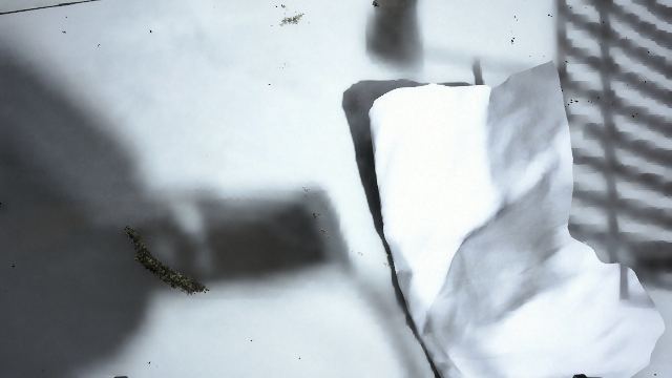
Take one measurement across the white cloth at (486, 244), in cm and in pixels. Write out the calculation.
True size ≈ 7.2 cm
Opposite edges: (398, 282), (570, 209)
Size in pixels = √((570 − 398)² + (282 − 209)²) = 187 px
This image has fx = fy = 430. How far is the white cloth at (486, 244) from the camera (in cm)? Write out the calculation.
Depth = focal length × true size ÷ size in pixels = 430 × 7.2 ÷ 187 = 16.6 cm
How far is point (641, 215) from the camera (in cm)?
18.9
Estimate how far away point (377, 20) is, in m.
0.204
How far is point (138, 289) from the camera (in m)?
0.180
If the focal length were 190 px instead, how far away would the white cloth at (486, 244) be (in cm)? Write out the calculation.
Depth = focal length × true size ÷ size in pixels = 190 × 7.2 ÷ 187 = 7.3 cm
